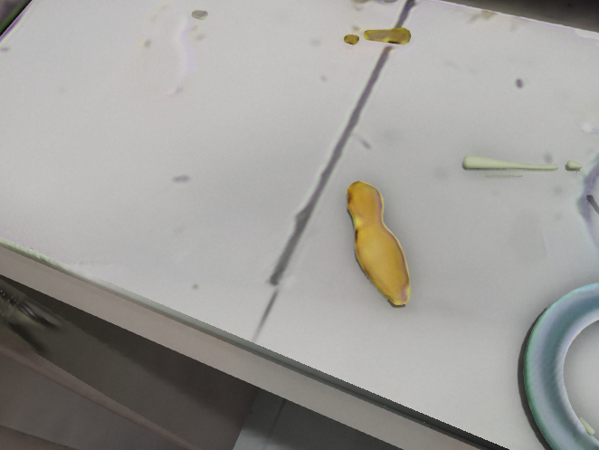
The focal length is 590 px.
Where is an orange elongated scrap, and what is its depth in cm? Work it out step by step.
Pixel: (395, 280)
Edges: (355, 252), (395, 237)
Size in the image = √((395 - 355)² + (252 - 237)²) = 43 px
Real size ≈ 1.5 cm
Distance from the camera = focal length × real size / size in the image = 590 × 1.5 / 43 = 20.6 cm
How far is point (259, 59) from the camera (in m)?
0.262
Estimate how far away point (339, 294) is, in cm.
20.8
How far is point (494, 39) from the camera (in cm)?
26.0
